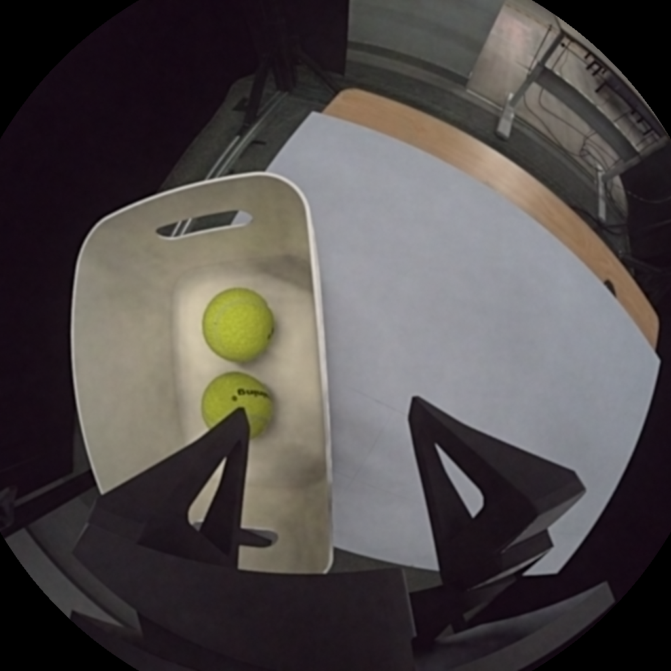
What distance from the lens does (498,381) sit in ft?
0.873

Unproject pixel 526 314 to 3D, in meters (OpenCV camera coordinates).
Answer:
(0.231, -0.025, 0.266)

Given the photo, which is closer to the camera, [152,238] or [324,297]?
[152,238]

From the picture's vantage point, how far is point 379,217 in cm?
27.1

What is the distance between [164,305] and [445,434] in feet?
0.916

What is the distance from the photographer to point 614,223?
87.7 cm

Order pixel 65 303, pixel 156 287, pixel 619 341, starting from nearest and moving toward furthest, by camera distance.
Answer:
pixel 156 287 → pixel 619 341 → pixel 65 303

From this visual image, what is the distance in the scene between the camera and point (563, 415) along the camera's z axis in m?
0.263

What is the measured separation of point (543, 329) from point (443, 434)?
0.296m

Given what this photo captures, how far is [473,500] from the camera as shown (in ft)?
0.868

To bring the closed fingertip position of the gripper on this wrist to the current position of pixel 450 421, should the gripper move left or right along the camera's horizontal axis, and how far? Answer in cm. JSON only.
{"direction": "right", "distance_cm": 4.2}

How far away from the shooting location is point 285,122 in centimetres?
89.6

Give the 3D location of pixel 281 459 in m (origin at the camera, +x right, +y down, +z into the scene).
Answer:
(-0.058, 0.133, 0.262)

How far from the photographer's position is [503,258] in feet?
0.877

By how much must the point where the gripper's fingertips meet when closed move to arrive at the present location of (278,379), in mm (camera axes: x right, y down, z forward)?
(-54, 10, 151)

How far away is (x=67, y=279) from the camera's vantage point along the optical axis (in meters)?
0.651

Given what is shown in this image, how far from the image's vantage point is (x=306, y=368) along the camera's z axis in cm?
26.3

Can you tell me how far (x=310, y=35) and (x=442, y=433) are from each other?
132.5 centimetres

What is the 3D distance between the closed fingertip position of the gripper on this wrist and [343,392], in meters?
0.159

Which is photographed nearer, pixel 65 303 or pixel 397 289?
pixel 397 289

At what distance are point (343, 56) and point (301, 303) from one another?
3.805 feet

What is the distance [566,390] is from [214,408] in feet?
1.373

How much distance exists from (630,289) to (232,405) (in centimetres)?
66.9

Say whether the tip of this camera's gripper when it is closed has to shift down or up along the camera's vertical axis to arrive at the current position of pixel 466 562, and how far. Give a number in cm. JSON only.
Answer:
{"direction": "down", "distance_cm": 3.5}

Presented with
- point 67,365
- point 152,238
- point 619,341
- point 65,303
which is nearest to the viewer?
point 152,238

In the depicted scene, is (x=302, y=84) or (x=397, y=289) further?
(x=302, y=84)

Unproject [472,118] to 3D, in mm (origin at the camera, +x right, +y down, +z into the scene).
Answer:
(685, -1084, 900)
